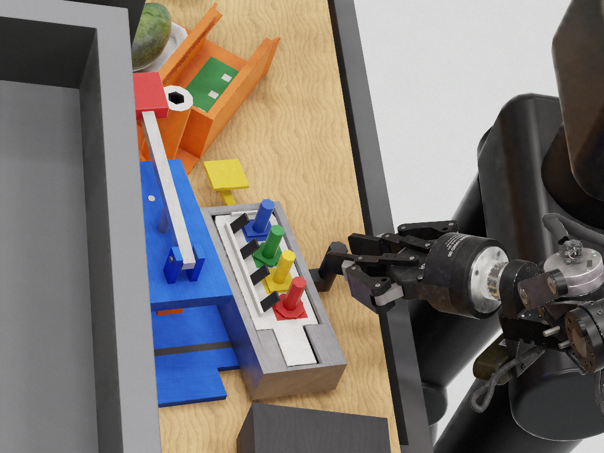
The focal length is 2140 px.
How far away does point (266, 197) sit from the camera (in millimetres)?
2180

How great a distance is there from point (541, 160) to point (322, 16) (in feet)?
1.210

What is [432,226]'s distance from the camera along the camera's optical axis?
2.047m

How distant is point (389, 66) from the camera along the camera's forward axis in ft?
12.149

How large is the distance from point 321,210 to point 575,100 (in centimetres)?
31.8

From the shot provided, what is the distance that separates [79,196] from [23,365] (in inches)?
6.22

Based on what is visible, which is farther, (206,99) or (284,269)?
(206,99)

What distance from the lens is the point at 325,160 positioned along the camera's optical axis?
7.343 ft

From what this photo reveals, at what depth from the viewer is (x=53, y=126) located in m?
1.538

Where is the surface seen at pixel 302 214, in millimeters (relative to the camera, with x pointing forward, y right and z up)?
(2179, 1, 12)

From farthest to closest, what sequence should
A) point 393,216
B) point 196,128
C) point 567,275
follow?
point 393,216 → point 196,128 → point 567,275

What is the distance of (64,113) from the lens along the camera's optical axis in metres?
1.549

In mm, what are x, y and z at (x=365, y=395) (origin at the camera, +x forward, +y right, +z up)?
(2047, 61, -162)

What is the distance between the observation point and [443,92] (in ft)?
12.135

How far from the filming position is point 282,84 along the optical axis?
229.5 centimetres

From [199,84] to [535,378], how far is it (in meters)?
0.479

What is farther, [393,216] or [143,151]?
[393,216]
